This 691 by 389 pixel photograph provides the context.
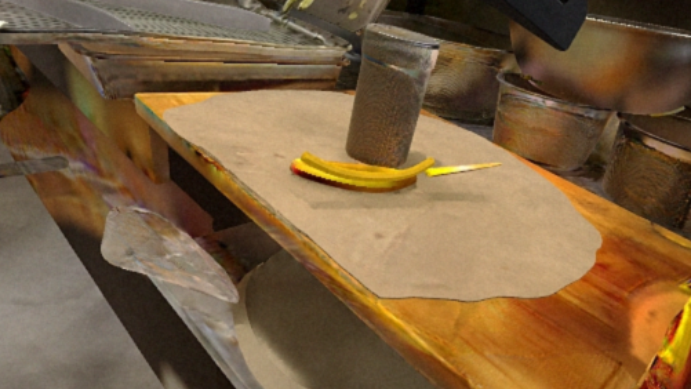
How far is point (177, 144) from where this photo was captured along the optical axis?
415 mm

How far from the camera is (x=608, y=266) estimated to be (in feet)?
1.015

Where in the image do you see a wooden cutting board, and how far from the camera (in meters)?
(517, 368), 0.209 meters

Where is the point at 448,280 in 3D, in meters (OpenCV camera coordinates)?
(0.067, 0.054, 0.265)

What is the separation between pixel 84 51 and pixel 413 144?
1.068 feet

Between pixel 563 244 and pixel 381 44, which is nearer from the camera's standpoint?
pixel 563 244

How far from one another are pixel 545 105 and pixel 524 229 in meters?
0.209

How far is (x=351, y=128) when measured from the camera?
0.405 meters

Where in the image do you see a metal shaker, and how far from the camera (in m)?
(403,76), 0.361 m

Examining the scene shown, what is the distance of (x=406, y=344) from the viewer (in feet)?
0.745

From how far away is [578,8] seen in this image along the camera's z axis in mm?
134

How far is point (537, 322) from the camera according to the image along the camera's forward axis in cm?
24.3

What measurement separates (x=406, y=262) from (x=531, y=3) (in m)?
0.186

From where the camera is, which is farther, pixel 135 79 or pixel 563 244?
pixel 135 79

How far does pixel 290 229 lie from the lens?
0.297 m

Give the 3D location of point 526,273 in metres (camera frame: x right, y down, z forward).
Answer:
(0.125, 0.054, 0.283)

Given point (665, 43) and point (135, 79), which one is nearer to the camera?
point (665, 43)

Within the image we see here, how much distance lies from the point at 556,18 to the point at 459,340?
0.161 meters

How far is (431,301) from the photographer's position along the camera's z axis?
0.814 ft

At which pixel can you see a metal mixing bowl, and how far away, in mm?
[635, 48], 404 mm
